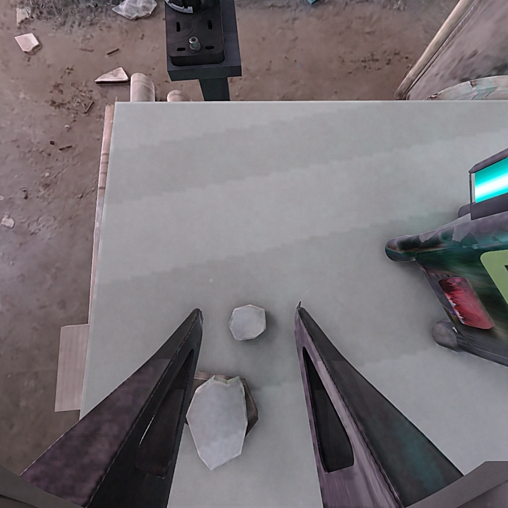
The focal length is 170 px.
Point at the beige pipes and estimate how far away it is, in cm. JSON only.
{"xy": [459, 10], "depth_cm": 39.3}
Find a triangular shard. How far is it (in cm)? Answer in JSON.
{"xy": [118, 72], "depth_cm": 58.1}
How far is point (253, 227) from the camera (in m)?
0.126
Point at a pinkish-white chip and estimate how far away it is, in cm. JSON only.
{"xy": [32, 45], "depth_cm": 59.4}
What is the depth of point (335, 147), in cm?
13.5
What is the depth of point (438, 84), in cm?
47.4
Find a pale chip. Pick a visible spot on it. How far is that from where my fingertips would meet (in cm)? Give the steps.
Where the fingertips would meet: pixel (248, 316), depth ≈ 10.2 cm
Pale chip: pixel (243, 323), depth ≈ 11.0 cm
Ahead = object depth - fingertip depth = 11.0 - 10.2 = 0.8 cm
Right of the fingertips ≈ -0.4 cm
Down from the fingertips ≈ 0.8 cm
Distance = √(ahead² + right² + down²) = √(0.8² + (-0.4)² + 0.8²) = 1.2 cm
